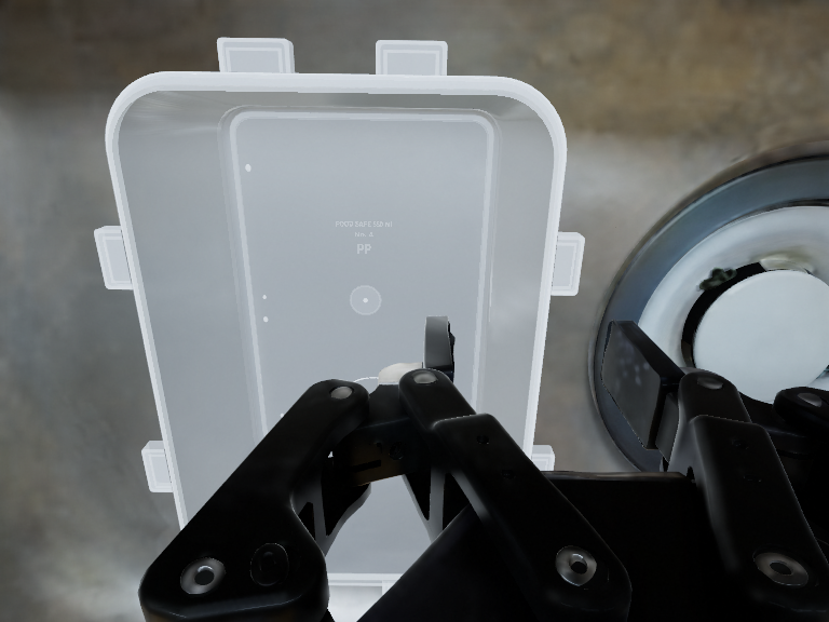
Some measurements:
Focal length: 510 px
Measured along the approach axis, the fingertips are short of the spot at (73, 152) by 68 mm.
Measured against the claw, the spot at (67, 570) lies left.
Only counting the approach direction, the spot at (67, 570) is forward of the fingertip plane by 45 mm.
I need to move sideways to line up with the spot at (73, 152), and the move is 176 mm to the left.
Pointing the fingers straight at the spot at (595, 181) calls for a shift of 40 mm to the right and 40 mm up.
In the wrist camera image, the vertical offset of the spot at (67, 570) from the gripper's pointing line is 155 mm down.
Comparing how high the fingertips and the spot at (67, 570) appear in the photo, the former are higher.
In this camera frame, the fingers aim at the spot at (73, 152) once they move up.
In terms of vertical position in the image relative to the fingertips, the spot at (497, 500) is further down.
